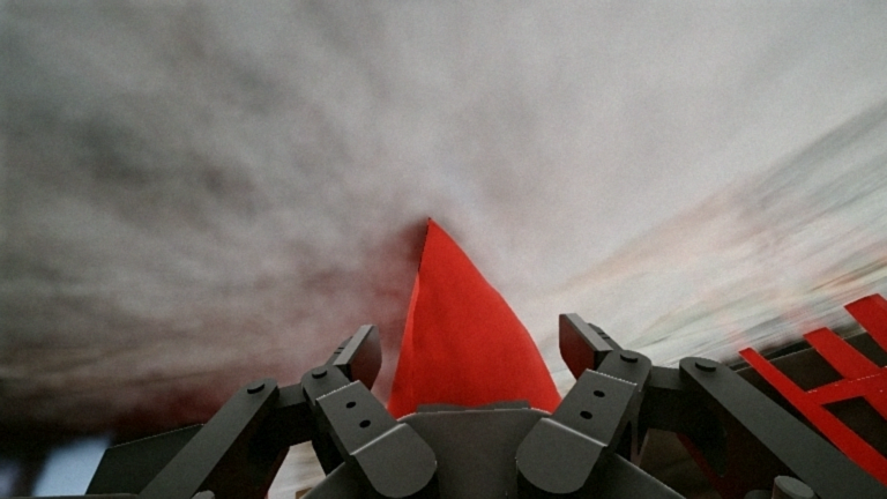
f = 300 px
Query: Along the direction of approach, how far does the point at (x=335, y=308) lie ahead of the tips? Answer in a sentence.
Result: For the fingertips to be even with the point at (x=335, y=308), the arm must advance 1.9 cm.
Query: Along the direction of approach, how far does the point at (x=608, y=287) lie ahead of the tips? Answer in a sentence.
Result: For the fingertips to be even with the point at (x=608, y=287), the arm must advance 10.2 cm.
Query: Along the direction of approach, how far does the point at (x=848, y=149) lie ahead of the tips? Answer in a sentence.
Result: For the fingertips to be even with the point at (x=848, y=149), the arm must advance 5.0 cm.
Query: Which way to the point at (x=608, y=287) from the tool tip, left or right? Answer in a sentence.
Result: Relative to the end effector, the point at (x=608, y=287) falls on the right.
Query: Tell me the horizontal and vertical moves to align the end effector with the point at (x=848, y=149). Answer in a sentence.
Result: The alignment correction needed for the point at (x=848, y=149) in the gripper's frame is 21.8 cm to the right and 9.3 cm up.
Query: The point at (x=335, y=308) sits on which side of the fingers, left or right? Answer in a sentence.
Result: With the gripper as reference, the point at (x=335, y=308) sits to the left.
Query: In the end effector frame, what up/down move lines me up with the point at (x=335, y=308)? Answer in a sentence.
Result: Looking through the wrist camera, the vertical separation between the gripper's forward line and the point at (x=335, y=308) is 0.4 cm up.
